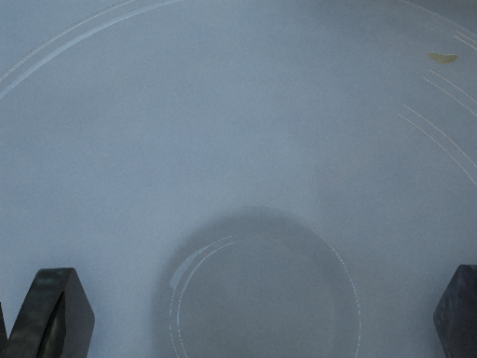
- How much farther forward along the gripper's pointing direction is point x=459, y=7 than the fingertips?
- 3.4 in
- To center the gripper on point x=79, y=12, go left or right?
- Left
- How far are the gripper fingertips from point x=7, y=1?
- 5.0 in
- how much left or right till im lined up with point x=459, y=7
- Right: 2.8 in
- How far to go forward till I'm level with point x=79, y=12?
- 3.4 in
